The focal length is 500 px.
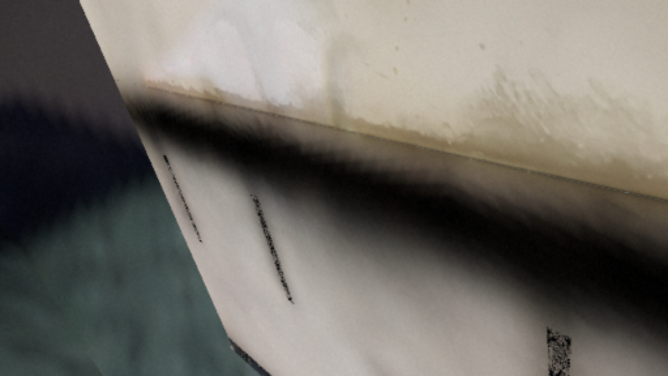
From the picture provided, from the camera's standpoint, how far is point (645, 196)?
44.3cm

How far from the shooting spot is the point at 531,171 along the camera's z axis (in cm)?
52.1

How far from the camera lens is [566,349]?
0.605 meters

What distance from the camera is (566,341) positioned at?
599mm

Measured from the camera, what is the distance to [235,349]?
1.946 m

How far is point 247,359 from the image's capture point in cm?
188.2

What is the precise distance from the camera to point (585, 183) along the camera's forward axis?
0.481 metres

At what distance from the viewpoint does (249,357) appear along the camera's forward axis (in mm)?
1832
